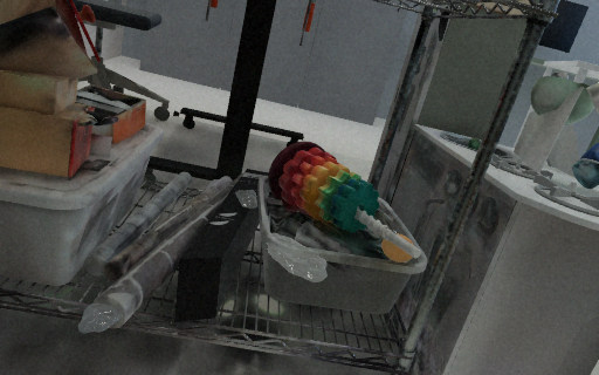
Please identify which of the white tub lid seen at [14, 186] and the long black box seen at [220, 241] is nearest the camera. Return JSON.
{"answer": "white tub lid"}
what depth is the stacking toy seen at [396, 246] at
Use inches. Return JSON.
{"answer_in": 30.3}
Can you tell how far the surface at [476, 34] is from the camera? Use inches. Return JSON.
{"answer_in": 42.9}
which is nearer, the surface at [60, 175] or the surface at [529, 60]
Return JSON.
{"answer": "surface at [529, 60]"}
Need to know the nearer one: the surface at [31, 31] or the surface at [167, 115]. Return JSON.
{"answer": "surface at [31, 31]"}
